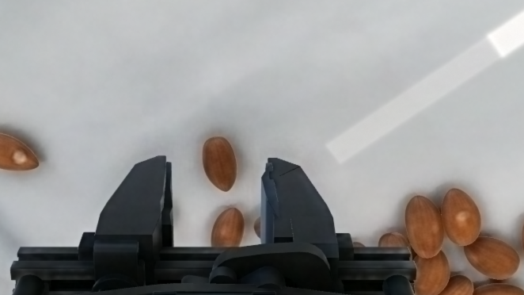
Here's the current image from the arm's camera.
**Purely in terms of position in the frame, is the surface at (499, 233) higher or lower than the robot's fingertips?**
lower

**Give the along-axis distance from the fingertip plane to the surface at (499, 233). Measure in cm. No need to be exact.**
2 centimetres

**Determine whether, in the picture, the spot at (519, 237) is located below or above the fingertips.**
below

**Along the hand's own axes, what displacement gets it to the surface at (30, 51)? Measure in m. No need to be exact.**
0.06 metres left, 0.04 metres up and 0.02 metres forward

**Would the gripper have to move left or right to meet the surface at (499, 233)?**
right

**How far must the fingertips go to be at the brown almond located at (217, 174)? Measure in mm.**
16 millimetres

